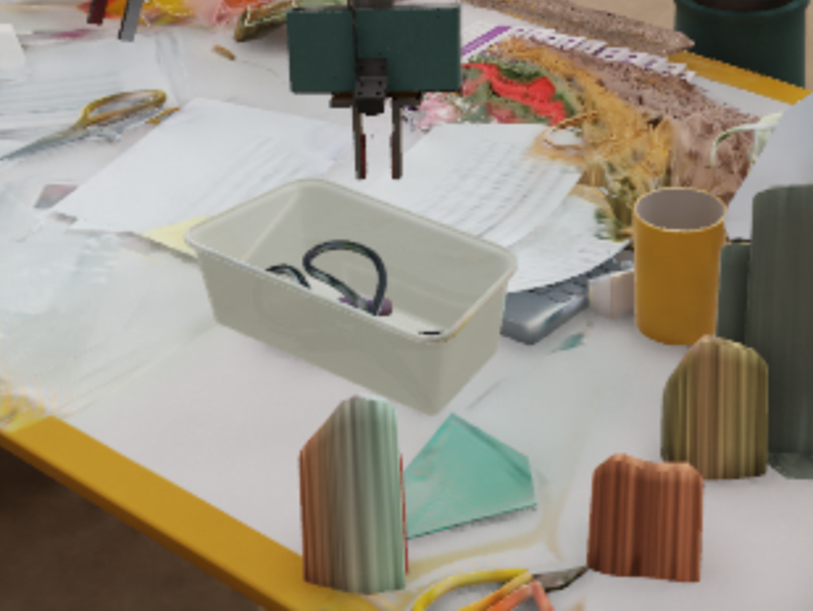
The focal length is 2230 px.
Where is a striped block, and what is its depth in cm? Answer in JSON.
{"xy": [359, 509], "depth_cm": 170.4}
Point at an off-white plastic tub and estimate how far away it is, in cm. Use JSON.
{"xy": [445, 291], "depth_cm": 204.4}
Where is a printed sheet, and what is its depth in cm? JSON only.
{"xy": [193, 156], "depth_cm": 239.3}
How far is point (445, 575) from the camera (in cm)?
174.1
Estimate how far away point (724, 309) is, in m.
1.869
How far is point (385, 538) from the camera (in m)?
1.713
